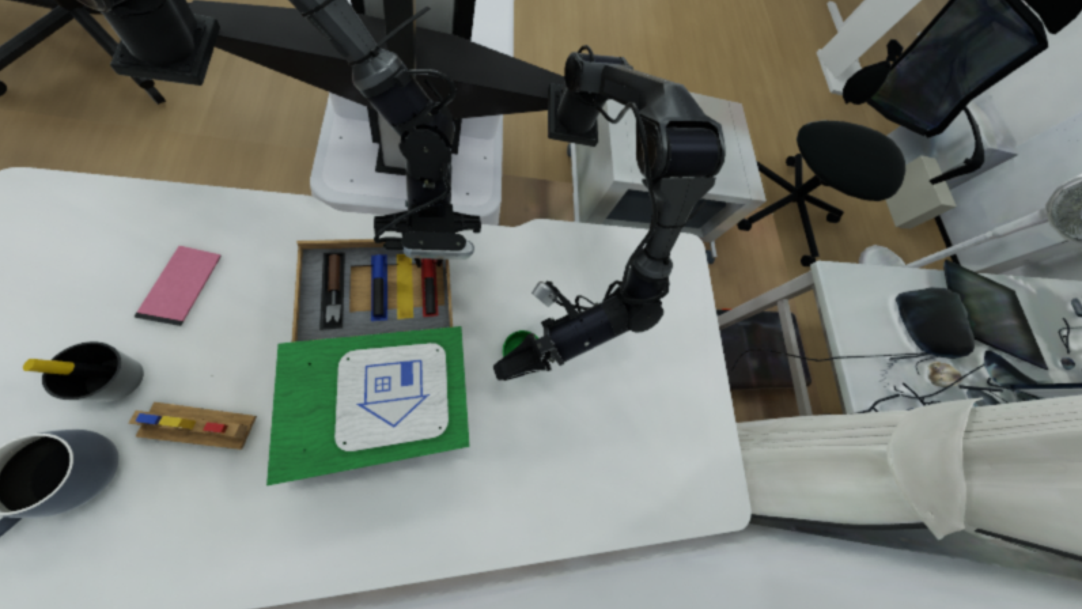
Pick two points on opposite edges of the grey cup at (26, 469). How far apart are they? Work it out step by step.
Physical size ≈ 9.2 cm
Edges: (14, 439), (45, 516)
Apparent size = √((45 − 14)² + (516 − 439)²) = 83 px
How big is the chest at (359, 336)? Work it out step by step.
Physical size ≈ 32.9 cm
Edges: (353, 239), (368, 466)
Apparent size = √((368 − 353)² + (466 − 239)²) = 227 px
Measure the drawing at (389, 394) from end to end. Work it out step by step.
Physical size ≈ 12.7 cm
Edges: (385, 348), (394, 444)
Apparent size = √((394 − 385)² + (444 − 348)²) = 96 px
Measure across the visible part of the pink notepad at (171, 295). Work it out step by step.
Physical size ≈ 11.5 cm
Edges: (157, 321), (198, 250)
Apparent size = √((198 − 157)² + (321 − 250)²) = 82 px
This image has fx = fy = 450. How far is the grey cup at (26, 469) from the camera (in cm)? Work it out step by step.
Depth = focal length × physical size ÷ apparent size = 450 × 9.2 ÷ 83 = 49.9 cm
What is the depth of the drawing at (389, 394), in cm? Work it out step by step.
Depth = focal length × physical size ÷ apparent size = 450 × 12.7 ÷ 96 = 59.5 cm
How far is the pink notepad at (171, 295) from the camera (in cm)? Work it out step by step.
Depth = focal length × physical size ÷ apparent size = 450 × 11.5 ÷ 82 = 63.1 cm
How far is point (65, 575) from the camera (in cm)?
52.8
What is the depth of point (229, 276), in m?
0.71
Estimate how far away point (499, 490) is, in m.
0.71
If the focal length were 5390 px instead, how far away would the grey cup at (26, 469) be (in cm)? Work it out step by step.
Depth = focal length × physical size ÷ apparent size = 5390 × 9.2 ÷ 83 = 597.4 cm
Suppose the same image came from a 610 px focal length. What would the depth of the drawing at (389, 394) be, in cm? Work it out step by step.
Depth = focal length × physical size ÷ apparent size = 610 × 12.7 ÷ 96 = 80.7 cm
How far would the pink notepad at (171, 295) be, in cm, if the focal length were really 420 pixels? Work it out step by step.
Depth = focal length × physical size ÷ apparent size = 420 × 11.5 ÷ 82 = 58.9 cm
